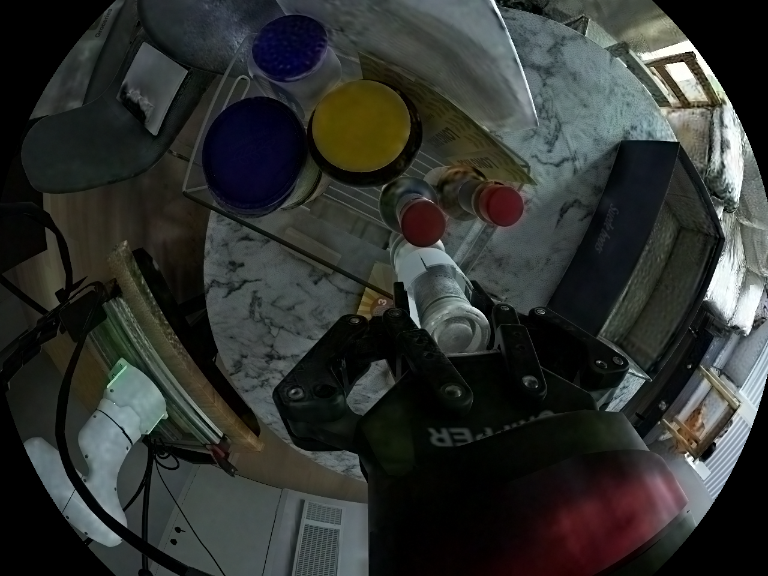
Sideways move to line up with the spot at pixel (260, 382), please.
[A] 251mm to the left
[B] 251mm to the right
A

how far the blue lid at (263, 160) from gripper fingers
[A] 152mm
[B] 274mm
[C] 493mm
A

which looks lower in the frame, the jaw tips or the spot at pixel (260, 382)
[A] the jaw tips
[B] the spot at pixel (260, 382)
B

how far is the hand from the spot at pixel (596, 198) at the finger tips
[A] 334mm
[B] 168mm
A

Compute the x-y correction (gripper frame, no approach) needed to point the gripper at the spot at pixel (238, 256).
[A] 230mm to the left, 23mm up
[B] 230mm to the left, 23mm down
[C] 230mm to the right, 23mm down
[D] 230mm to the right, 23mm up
B

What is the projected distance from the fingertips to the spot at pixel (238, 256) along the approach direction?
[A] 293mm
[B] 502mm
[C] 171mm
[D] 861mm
C

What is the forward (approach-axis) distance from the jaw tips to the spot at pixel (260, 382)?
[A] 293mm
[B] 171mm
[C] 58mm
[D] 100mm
B

